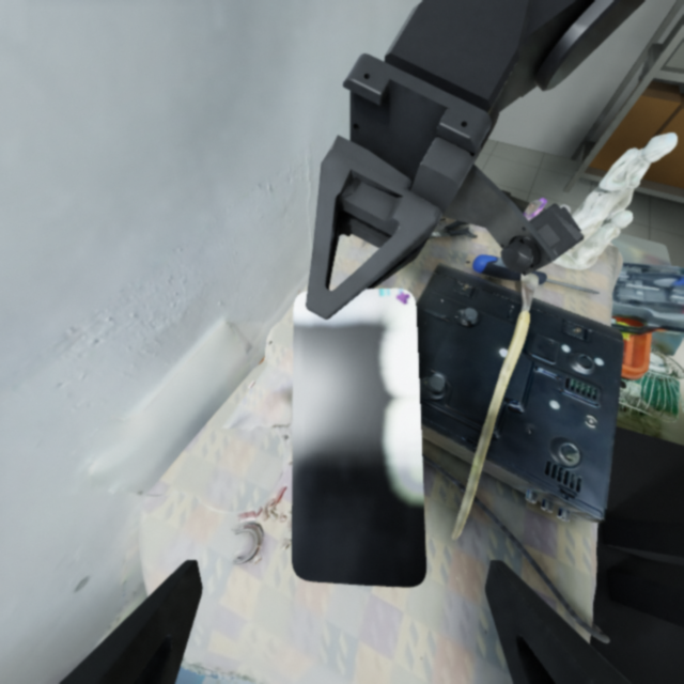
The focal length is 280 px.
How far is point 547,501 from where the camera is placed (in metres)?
0.234

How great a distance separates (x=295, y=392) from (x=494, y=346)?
23.0cm

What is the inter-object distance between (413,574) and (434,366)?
0.575 feet

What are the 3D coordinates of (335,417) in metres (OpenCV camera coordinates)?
(-0.004, 0.041, 0.151)

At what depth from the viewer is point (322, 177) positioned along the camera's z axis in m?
0.140

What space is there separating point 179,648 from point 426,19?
255mm

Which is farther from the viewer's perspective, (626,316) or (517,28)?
(626,316)

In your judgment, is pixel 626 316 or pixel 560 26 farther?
pixel 626 316

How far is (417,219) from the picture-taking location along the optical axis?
0.136 meters

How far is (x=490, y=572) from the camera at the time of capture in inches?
3.27

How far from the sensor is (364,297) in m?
0.155

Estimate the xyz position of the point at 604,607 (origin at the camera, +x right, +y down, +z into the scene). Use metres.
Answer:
(0.511, 0.517, 0.536)

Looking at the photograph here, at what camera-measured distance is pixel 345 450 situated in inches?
5.88

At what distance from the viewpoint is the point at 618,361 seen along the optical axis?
0.921 feet

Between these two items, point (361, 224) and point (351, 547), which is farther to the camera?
point (361, 224)

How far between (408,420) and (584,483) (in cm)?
19.5

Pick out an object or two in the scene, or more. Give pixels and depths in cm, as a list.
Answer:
- black power cord (599, 636): 19.7 cm
- paintbrush (522, 327): 29.2 cm
- white statue (637, 162): 30.4 cm
- phone (344, 424): 15.0 cm

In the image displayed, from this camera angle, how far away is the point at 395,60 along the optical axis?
0.131 metres
